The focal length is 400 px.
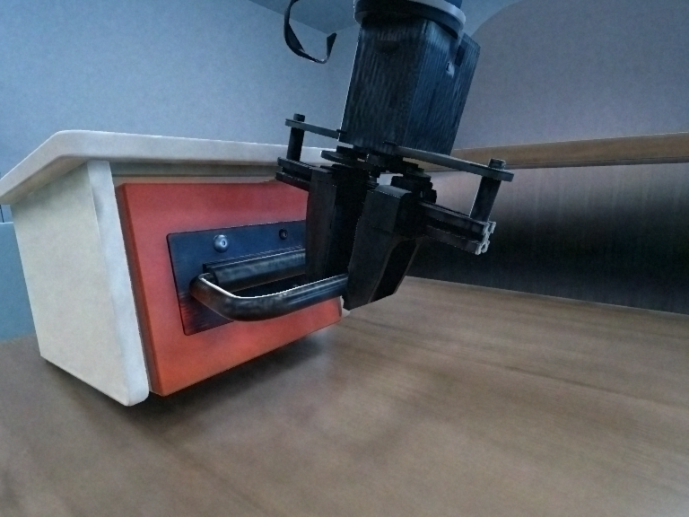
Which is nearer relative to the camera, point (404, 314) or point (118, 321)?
point (118, 321)

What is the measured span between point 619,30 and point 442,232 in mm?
414

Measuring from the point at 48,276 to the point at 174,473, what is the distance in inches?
4.88

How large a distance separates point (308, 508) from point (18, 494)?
0.101 meters

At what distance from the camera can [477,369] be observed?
218 mm

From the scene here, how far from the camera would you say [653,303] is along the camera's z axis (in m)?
0.412

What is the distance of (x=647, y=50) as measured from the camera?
1.259ft

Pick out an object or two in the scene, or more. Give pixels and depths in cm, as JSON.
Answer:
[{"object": "white drawer box", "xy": [204, 270], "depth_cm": 17.5}]

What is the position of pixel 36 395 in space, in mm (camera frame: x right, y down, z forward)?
(-157, 70, 202)

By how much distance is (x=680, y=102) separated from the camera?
14.76 inches

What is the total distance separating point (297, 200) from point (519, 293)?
0.794 ft

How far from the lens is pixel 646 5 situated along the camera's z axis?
0.379m

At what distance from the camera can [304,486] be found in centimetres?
13.7

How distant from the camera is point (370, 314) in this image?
1.027 ft

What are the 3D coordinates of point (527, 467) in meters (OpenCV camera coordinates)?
(0.066, 0.075, 0.143)

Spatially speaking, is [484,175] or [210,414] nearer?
[484,175]

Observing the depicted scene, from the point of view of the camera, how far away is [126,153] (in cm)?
14.6

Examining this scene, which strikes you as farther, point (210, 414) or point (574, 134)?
point (574, 134)
